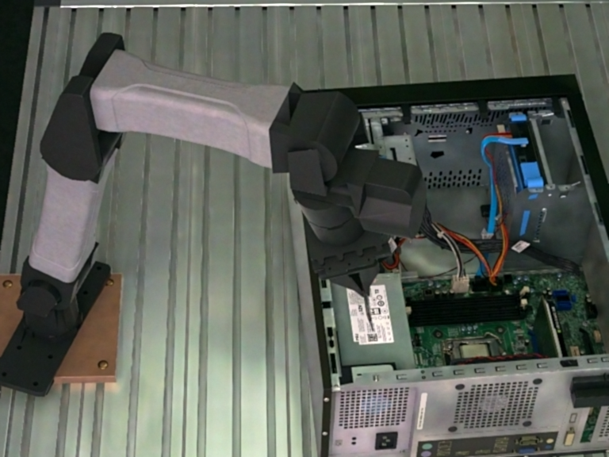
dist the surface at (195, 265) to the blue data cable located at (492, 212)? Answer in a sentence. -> That's roughly 0.38m.
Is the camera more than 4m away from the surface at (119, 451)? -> Nope
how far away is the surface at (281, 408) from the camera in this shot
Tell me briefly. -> Approximately 1.67m.
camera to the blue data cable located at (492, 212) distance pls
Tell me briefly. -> 1.79m.
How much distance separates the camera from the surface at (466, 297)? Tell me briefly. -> Somewhere near 1.75m.
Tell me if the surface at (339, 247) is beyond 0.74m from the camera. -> Yep
